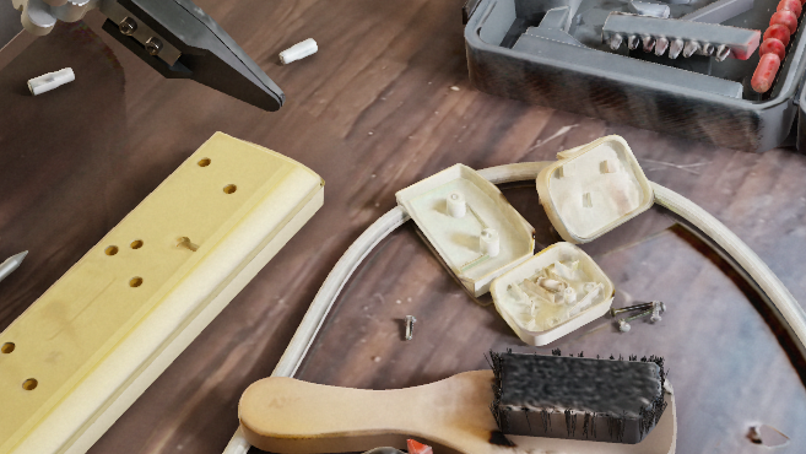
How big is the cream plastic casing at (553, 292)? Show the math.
True span ≈ 5.0 cm
Edges: (506, 321), (598, 266)
Span in pixels = sqrt((598 - 506)^2 + (321 - 266)^2) = 107 px
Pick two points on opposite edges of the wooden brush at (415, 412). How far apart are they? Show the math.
True span ≈ 17.8 cm
Edges: (238, 410), (675, 415)
Span in pixels = sqrt((675 - 238)^2 + (415 - 410)^2) = 437 px
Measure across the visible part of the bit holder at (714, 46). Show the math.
True span ≈ 7.6 cm
Edges: (602, 29), (755, 48)
Span in pixels = sqrt((755 - 602)^2 + (48 - 29)^2) = 154 px
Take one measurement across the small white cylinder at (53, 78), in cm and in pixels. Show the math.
True span ≈ 2.4 cm
Edges: (29, 88), (73, 72)
Span in pixels = sqrt((73 - 29)^2 + (88 - 72)^2) = 47 px
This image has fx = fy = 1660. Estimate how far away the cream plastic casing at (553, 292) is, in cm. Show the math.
Distance = focal length * true span / span in pixels = 1660 * 5.0 / 107 = 77.6 cm
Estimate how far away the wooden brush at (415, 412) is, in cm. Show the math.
Distance = focal length * true span / span in pixels = 1660 * 17.8 / 437 = 67.6 cm
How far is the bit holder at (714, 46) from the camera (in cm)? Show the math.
Distance = focal length * true span / span in pixels = 1660 * 7.6 / 154 = 81.9 cm
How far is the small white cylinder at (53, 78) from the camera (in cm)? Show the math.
Distance = focal length * true span / span in pixels = 1660 * 2.4 / 47 = 84.8 cm
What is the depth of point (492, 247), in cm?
75.1
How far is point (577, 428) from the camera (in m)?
0.660
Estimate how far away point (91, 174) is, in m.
0.810
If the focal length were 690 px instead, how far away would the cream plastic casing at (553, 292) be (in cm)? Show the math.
Distance = focal length * true span / span in pixels = 690 * 5.0 / 107 = 32.2 cm
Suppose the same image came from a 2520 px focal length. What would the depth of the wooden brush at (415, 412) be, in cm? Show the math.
Distance = focal length * true span / span in pixels = 2520 * 17.8 / 437 = 102.6 cm
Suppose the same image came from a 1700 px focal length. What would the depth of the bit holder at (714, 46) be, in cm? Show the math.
Distance = focal length * true span / span in pixels = 1700 * 7.6 / 154 = 83.9 cm
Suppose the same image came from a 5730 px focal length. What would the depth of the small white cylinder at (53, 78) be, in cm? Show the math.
Distance = focal length * true span / span in pixels = 5730 * 2.4 / 47 = 292.6 cm
